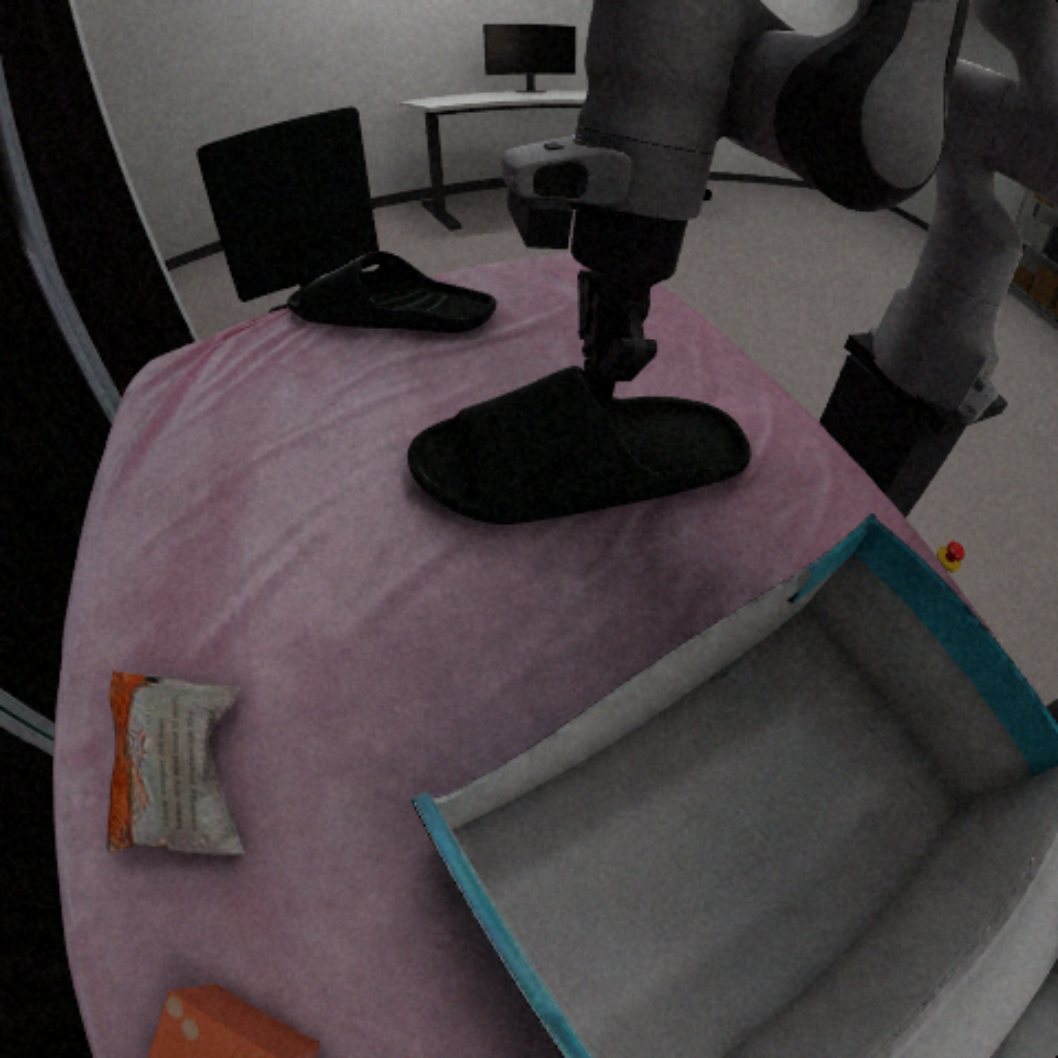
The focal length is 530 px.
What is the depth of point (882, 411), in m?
0.503
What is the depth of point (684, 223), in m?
0.284
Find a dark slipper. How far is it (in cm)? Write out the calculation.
Pixel: (536, 435)
Opposite edges: (562, 368), (589, 511)
Span in pixels = √((589 - 562)² + (511 - 368)²) = 146 px
Actual span ≈ 10.6 cm
Depth = focal length · actual span / span in pixels = 530 · 10.6 / 146 = 38.5 cm
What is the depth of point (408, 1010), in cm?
18.2
